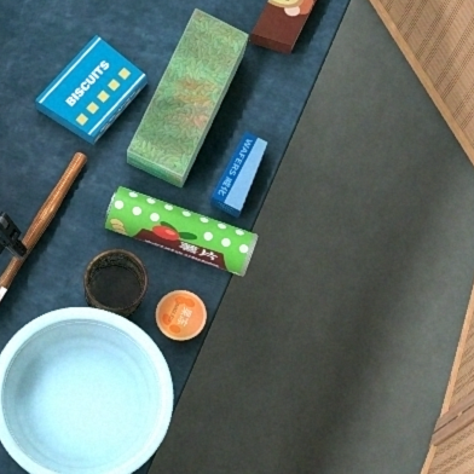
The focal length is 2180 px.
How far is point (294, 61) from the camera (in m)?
3.462
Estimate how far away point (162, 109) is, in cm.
332.3
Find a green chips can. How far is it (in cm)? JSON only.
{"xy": [132, 208], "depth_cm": 331.3}
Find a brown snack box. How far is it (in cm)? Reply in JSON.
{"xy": [275, 18], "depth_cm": 341.9}
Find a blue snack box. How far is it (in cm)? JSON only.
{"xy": [96, 80], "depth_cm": 336.2}
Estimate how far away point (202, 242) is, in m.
3.318
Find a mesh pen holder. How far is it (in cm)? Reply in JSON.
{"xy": [100, 285], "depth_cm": 335.1}
